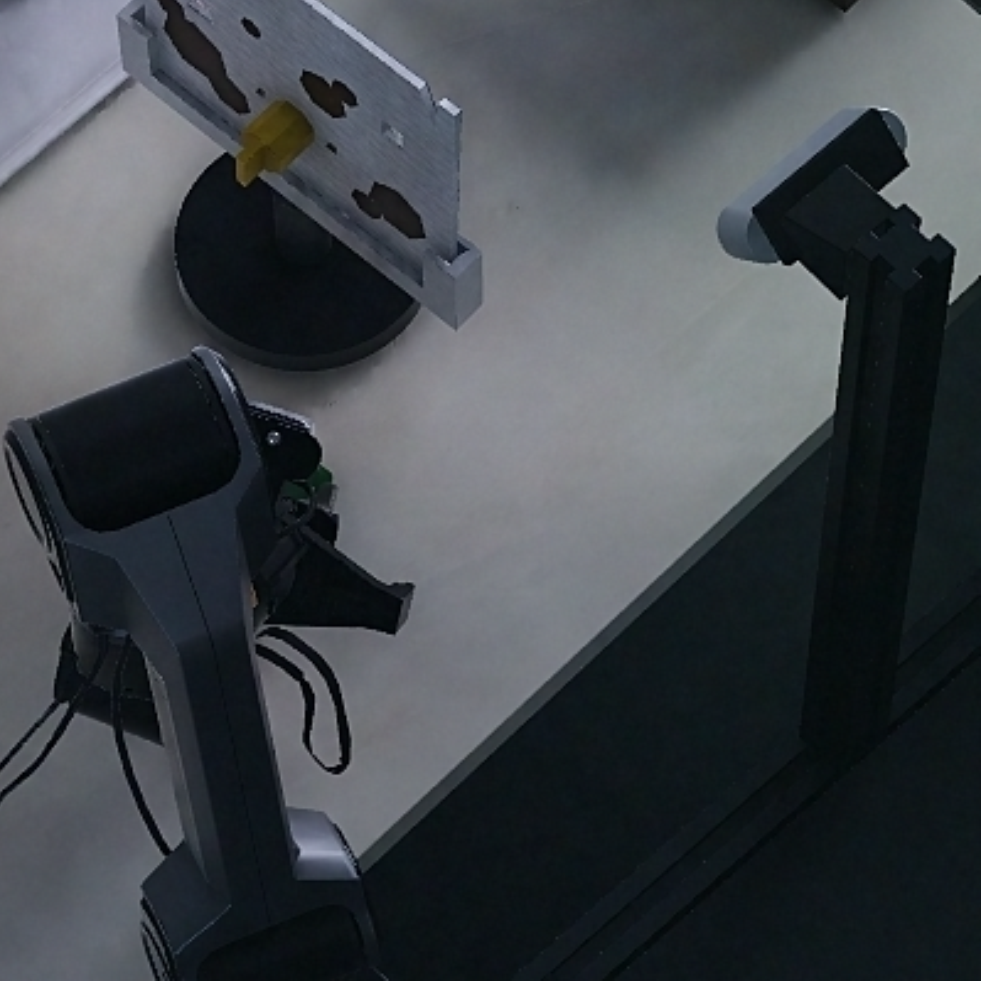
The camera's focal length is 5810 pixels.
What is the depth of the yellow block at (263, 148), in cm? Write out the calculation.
Real size: about 4.3 cm
Opposite edges: (236, 174), (302, 113)
Size in pixels = sqrt((302 - 236)^2 + (174 - 113)^2) = 90 px
Distance = focal length * real size / size in pixels = 5810 * 4.3 / 90 = 277.6 cm
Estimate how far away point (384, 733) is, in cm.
279.9
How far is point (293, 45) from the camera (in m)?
2.734
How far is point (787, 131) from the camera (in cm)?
293.2
